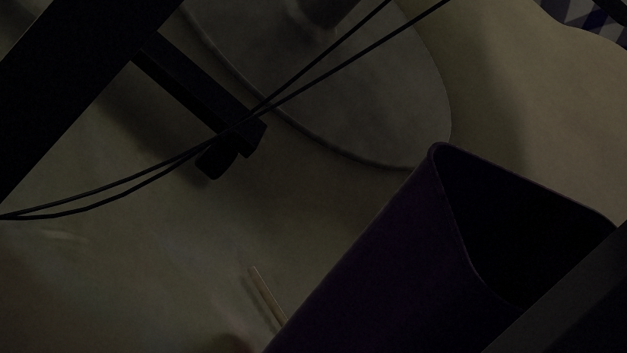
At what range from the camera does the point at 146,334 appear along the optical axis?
275.9cm

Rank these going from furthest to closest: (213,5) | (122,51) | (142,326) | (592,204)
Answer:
(592,204) > (213,5) > (142,326) > (122,51)

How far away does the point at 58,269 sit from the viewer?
8.959ft

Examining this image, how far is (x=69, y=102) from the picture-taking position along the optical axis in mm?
2107

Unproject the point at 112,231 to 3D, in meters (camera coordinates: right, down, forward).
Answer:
(-0.239, 0.065, 2.853)

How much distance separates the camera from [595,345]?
2167 millimetres

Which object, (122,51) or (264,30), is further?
(264,30)

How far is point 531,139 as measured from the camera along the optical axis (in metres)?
3.79

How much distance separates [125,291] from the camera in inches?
109.80

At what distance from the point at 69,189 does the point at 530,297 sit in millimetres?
559

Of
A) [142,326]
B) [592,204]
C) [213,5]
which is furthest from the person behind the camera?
[592,204]

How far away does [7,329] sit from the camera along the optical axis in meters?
2.60

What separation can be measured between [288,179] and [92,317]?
1.840 ft

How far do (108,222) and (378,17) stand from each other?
37.23 inches

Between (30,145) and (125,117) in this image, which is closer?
(30,145)

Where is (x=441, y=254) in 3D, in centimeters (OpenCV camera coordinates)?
(13.4, 8.2, 252.3)

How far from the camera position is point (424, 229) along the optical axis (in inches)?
100.70

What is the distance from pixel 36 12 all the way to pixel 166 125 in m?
0.22

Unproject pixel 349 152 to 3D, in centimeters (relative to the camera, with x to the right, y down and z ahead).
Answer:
(5.1, -3.3, 334.7)

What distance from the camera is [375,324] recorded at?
2.58 meters

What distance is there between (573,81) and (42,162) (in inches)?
56.23

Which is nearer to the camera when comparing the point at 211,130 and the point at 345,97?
the point at 211,130

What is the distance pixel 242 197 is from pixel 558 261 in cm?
48.4
